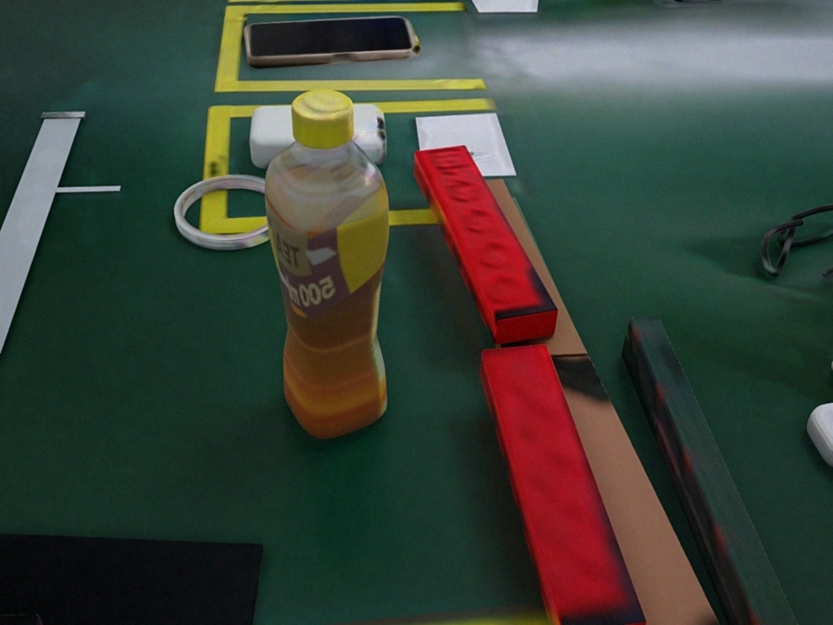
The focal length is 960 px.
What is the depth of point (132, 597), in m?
0.520
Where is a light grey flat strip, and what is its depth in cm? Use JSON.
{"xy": [17, 221], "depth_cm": 76.7}
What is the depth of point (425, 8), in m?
1.084
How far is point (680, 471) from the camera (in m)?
0.575
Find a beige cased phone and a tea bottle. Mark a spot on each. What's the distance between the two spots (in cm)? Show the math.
Beige cased phone: at (372, 45), depth: about 99.1 cm
Tea bottle: at (323, 200), depth: about 48.9 cm
Difference in the image plane: about 21.8 cm
Depth difference = 99.1 - 48.9 = 50.2 cm
Distance = sqrt(difference in the image plane^2 + depth difference^2) = sqrt(21.8^2 + 50.2^2) = 54.7 cm
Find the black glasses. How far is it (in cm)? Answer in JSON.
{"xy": [795, 223], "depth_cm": 75.5}
